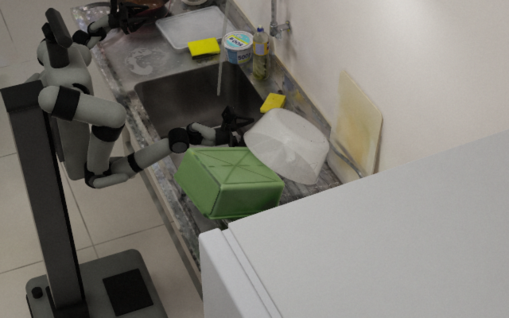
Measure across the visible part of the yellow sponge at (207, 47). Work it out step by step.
True span ≈ 11.6 cm
Opposite edges: (189, 51), (218, 45)
Span in pixels = √((218 − 189)² + (51 − 45)²) = 30 px
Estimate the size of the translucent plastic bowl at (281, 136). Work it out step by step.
True span ≈ 24.5 cm
Opposite edges: (256, 122), (322, 167)
Span in pixels = √((322 − 256)² + (167 − 122)²) = 80 px
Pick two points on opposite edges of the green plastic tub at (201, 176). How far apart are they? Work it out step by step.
True span ≈ 31.2 cm
Opposite edges: (178, 183), (284, 183)
Span in pixels = 284 − 178 = 106 px
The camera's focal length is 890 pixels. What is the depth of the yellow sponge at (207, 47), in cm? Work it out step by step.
Distance = focal length × true span / span in pixels = 890 × 11.6 / 30 = 344.1 cm
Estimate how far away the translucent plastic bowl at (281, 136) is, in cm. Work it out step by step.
Distance = focal length × true span / span in pixels = 890 × 24.5 / 80 = 272.6 cm
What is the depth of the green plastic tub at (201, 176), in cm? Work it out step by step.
Distance = focal length × true span / span in pixels = 890 × 31.2 / 106 = 262.0 cm
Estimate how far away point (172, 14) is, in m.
3.635
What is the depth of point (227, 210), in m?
2.529
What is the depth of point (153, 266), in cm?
380.4
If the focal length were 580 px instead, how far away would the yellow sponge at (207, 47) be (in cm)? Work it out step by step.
Distance = focal length × true span / span in pixels = 580 × 11.6 / 30 = 224.3 cm
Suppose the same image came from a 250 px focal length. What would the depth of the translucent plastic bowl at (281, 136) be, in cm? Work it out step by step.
Distance = focal length × true span / span in pixels = 250 × 24.5 / 80 = 76.6 cm
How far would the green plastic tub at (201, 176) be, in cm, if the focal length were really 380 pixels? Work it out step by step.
Distance = focal length × true span / span in pixels = 380 × 31.2 / 106 = 111.8 cm
